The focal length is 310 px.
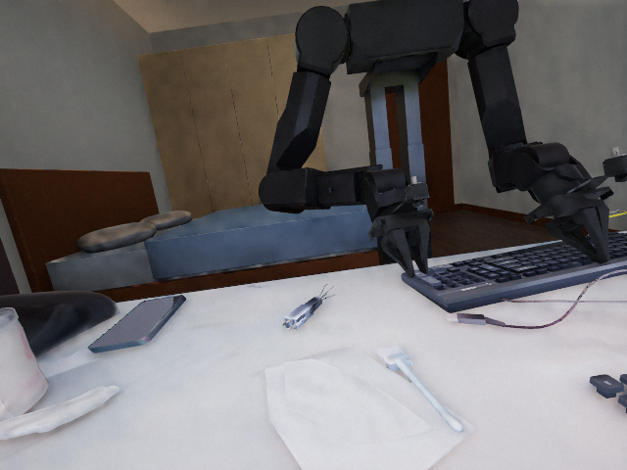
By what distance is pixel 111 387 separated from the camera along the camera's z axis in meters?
0.332

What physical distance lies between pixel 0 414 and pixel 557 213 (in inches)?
27.83

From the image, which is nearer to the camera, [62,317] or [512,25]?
[62,317]

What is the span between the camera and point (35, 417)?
29.8cm

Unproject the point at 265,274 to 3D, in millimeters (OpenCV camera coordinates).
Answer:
(-268, 224, 1738)

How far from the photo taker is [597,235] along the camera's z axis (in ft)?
1.425

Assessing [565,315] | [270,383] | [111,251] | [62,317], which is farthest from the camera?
[111,251]

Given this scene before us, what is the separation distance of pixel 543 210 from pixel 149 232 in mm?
2135

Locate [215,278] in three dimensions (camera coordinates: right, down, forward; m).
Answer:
(-0.553, 0.245, 1.734)

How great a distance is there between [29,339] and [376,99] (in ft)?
2.878

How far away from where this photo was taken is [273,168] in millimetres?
778

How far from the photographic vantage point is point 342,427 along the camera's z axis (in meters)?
0.243

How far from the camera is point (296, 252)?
1709 mm

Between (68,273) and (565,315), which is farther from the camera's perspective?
(68,273)

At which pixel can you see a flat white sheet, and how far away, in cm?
[323, 390], 28.1 cm

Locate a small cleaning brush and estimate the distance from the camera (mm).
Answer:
[393,352], 326 mm

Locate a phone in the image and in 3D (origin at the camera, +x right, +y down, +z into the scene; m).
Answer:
(120, 337), at (-0.282, 0.149, 0.450)

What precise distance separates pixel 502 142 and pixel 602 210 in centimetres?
41.4

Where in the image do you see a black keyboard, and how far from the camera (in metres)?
[448, 296], 0.411 metres

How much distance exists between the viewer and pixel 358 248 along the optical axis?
1715 mm

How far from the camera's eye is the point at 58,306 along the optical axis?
47.5 centimetres
